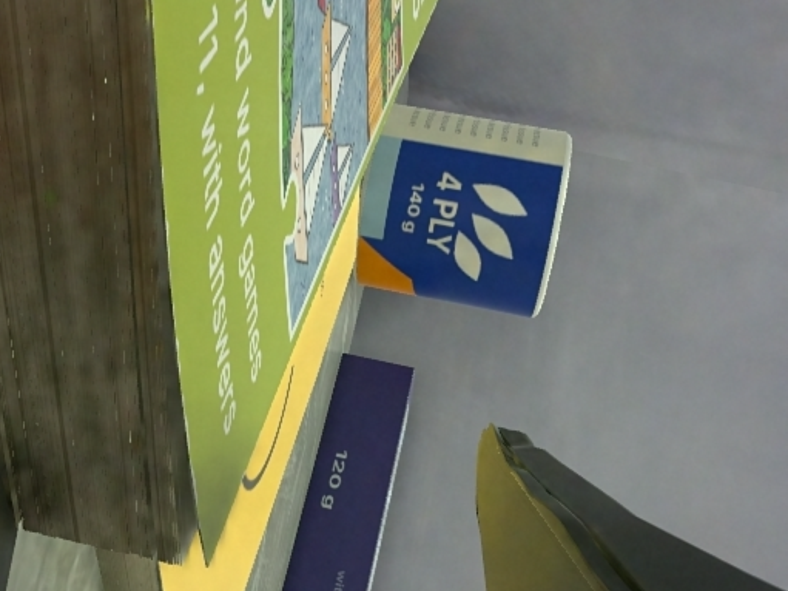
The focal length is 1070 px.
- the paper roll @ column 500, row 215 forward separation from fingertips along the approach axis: 32cm.
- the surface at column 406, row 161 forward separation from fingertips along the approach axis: 35cm.
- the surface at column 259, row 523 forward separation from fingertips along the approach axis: 10cm.
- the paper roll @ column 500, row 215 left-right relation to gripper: Right.
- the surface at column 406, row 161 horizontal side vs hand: Right.
